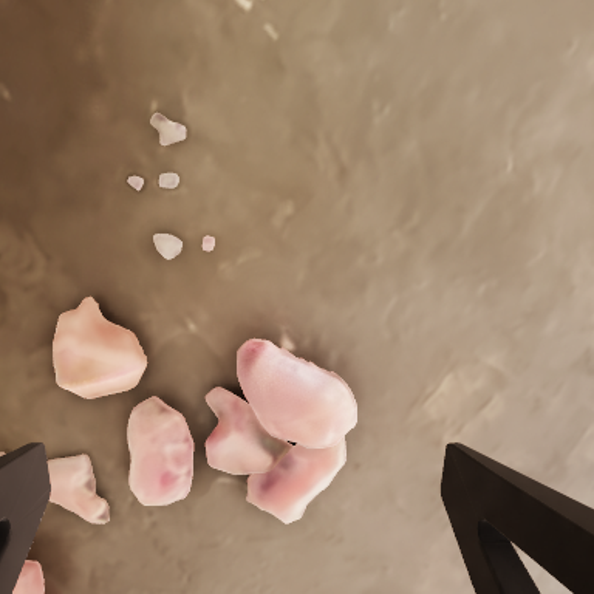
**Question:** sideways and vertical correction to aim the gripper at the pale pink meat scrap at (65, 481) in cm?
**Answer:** left 9.4 cm / down 9.1 cm

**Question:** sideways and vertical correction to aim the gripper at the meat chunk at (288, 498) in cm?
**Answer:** right 1.9 cm / down 9.5 cm

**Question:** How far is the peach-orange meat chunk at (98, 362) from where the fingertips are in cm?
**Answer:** 11.4 cm

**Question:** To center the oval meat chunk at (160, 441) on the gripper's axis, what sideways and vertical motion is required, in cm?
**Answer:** left 4.2 cm / down 6.1 cm

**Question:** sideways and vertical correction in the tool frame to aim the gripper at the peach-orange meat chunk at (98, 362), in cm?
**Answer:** left 6.9 cm / down 2.3 cm

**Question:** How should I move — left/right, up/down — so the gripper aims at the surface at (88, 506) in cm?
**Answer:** left 8.3 cm / down 10.6 cm

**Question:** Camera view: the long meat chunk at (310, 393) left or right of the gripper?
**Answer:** right

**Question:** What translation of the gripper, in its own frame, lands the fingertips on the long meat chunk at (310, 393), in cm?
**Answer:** right 2.6 cm / down 3.1 cm / forward 7.7 cm

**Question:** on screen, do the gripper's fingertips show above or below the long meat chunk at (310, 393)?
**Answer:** below

